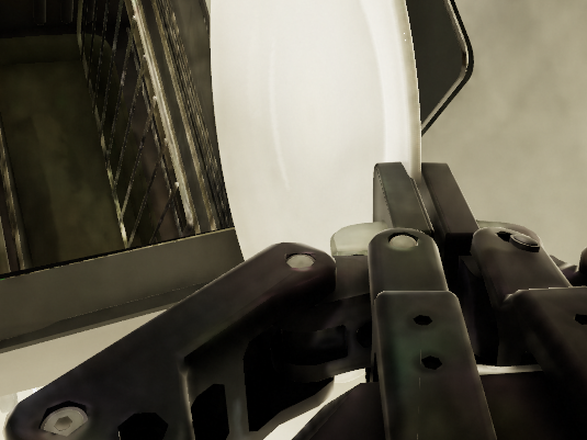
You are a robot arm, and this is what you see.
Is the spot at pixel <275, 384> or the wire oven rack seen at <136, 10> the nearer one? spot at pixel <275, 384>
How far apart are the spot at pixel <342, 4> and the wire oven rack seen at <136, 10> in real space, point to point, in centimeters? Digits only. 20.2
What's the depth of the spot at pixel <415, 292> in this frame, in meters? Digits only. 0.101
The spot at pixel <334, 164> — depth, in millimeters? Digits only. 222
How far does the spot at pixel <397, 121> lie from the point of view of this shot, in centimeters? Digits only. 16.2
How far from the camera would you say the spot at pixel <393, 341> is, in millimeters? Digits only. 90
